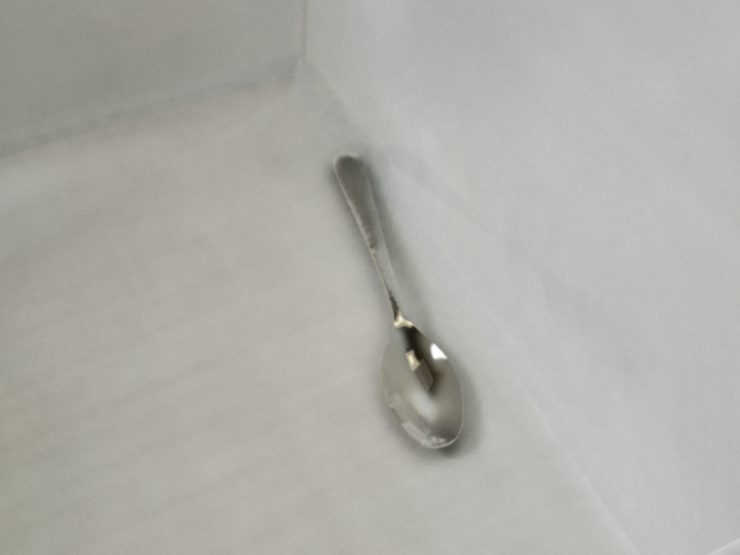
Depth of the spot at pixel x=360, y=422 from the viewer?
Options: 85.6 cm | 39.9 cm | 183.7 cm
39.9 cm
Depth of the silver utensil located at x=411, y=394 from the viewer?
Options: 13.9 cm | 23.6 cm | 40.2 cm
40.2 cm
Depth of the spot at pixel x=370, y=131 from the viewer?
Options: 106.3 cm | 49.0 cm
49.0 cm
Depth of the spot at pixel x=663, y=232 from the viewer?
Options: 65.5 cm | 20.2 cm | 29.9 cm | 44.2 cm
29.9 cm
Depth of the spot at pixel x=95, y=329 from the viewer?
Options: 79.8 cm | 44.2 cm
44.2 cm
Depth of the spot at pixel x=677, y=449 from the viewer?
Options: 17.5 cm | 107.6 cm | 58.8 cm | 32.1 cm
32.1 cm
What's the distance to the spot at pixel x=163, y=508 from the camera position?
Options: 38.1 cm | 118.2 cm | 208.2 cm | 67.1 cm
38.1 cm
